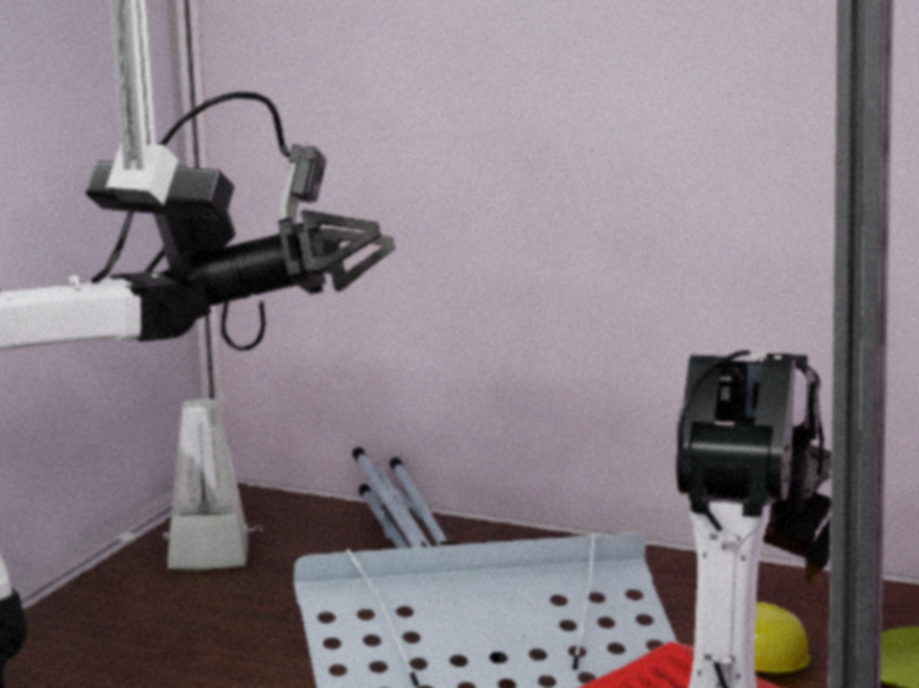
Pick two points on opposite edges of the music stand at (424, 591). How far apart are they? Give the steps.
Actual size ~ 39.8 cm
Opposite edges: (298, 602), (650, 572)
Apparent size = sqrt((650 - 298)**2 + (602 - 572)**2) = 353 px
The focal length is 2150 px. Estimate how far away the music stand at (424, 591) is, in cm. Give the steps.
Depth = focal length * actual size / apparent size = 2150 * 39.8 / 353 = 242.4 cm
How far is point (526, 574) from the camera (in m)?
2.41
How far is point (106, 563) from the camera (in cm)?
269.1
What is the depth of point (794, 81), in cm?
244.5
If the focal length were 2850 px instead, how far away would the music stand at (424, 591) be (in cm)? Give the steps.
Depth = focal length * actual size / apparent size = 2850 * 39.8 / 353 = 321.3 cm
